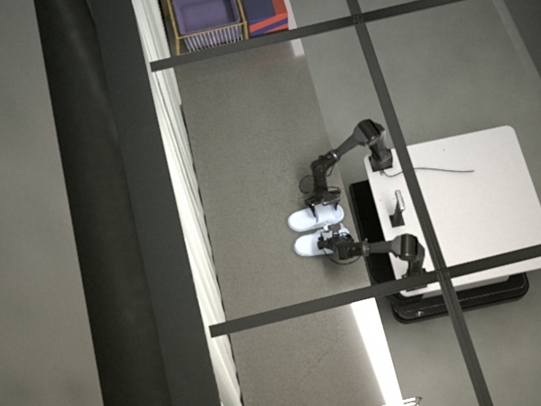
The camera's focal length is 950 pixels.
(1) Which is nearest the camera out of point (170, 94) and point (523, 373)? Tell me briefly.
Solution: The nearer one is point (170, 94).
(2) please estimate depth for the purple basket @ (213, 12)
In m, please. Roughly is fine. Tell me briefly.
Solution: The purple basket @ (213, 12) sits about 4.4 metres away.
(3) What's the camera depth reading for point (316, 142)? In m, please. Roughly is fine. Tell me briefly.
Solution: 4.2 metres or so.
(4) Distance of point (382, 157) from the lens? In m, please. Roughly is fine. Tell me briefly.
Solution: The camera is 4.1 metres from point (382, 157).
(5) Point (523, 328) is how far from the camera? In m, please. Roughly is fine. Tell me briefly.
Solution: Point (523, 328) sits about 4.7 metres away.
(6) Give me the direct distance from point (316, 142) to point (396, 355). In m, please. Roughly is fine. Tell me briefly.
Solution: That's roughly 1.2 metres.
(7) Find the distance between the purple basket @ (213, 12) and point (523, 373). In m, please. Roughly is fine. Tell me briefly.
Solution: My estimate is 2.3 metres.
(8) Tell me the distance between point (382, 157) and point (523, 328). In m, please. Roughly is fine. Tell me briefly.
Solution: 1.3 metres
